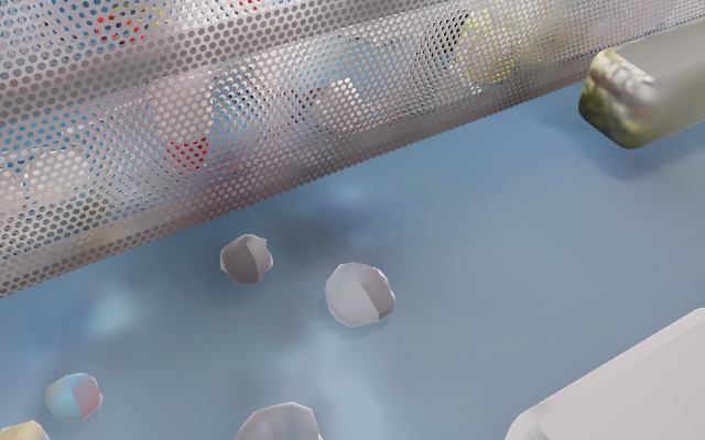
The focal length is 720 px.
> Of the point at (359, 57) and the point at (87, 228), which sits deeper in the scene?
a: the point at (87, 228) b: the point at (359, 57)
b: the point at (359, 57)
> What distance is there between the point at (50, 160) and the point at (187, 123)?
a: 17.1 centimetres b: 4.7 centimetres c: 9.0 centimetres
a: 17.1 centimetres
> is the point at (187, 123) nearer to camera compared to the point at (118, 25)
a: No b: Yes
b: Yes
